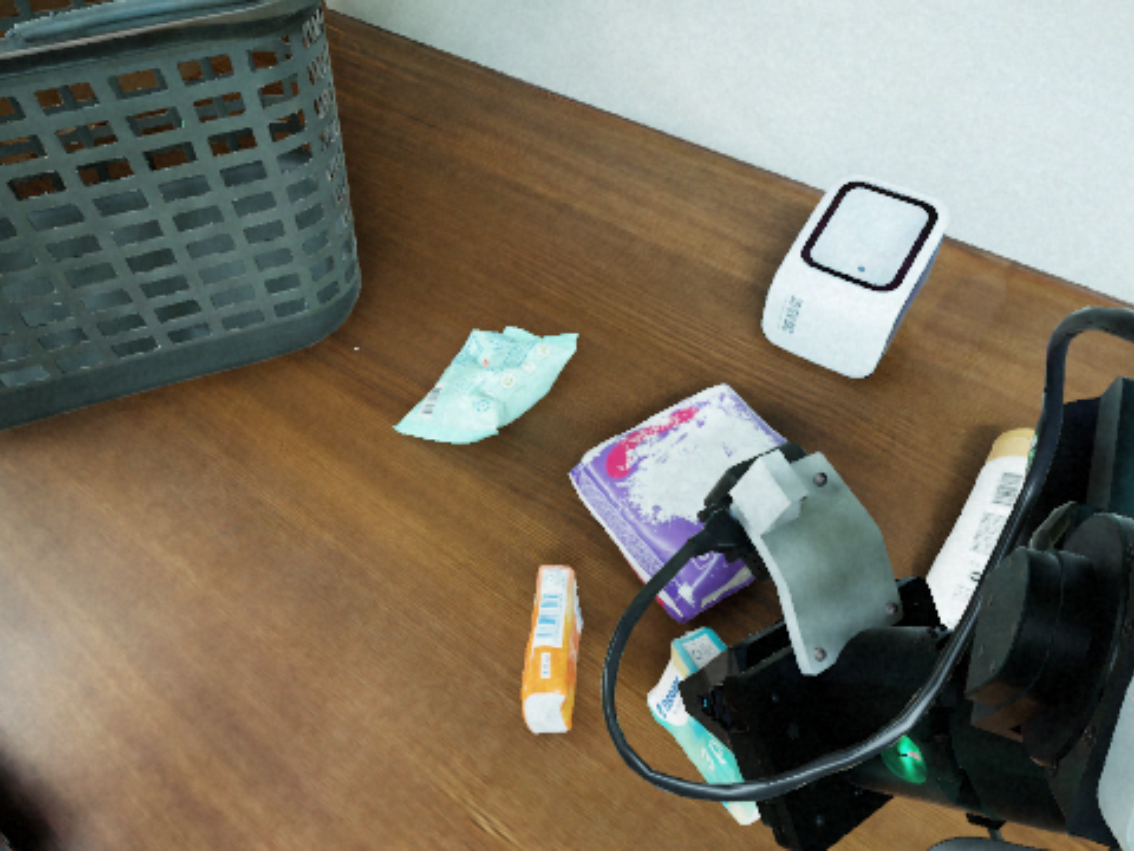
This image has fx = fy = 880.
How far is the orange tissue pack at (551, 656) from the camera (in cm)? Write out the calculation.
True size ~ 8.6 cm
Edges: (543, 732), (562, 565)
Apparent size = sqrt((562 - 543)**2 + (732 - 565)**2) = 168 px
Distance = focal length * true size / apparent size = 880 * 8.6 / 168 = 45.0 cm
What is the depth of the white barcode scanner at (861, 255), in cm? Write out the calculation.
True size ~ 13.6 cm
Edges: (810, 359), (896, 186)
Apparent size = sqrt((896 - 810)**2 + (359 - 186)**2) = 193 px
Distance = focal length * true size / apparent size = 880 * 13.6 / 193 = 62.0 cm
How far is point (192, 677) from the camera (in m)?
0.498
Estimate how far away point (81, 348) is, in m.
0.584
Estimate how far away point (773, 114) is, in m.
0.768
